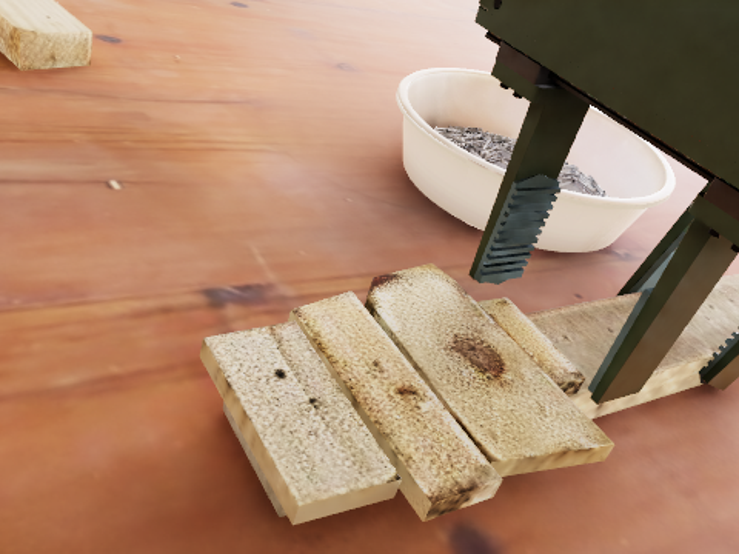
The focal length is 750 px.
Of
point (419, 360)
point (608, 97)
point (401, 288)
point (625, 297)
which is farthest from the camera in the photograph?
point (625, 297)

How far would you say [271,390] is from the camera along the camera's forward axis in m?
0.231

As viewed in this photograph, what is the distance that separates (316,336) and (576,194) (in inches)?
7.41

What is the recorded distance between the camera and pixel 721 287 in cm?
39.4

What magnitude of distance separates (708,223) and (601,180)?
11.87 inches

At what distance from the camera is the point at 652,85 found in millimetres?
221

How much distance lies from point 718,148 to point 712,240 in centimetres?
3.1

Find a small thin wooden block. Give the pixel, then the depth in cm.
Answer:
(570,371), 28.0 cm

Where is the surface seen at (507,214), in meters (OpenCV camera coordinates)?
(0.054, -0.024, 0.292)

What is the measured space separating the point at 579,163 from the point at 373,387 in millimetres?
330

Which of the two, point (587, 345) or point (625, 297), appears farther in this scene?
point (625, 297)

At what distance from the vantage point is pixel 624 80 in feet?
0.750

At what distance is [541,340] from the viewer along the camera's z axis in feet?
0.957

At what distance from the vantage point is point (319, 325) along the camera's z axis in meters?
0.263

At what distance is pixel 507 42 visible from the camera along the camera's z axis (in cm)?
26.8

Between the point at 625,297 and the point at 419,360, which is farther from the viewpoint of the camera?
the point at 625,297

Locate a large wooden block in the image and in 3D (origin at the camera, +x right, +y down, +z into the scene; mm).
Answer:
(488,362), at (43, 31, 271)

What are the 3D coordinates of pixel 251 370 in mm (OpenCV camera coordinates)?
(-37, 29, 236)

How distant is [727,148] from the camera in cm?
20.3

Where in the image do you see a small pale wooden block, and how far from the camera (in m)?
[279, 402], 0.227 m
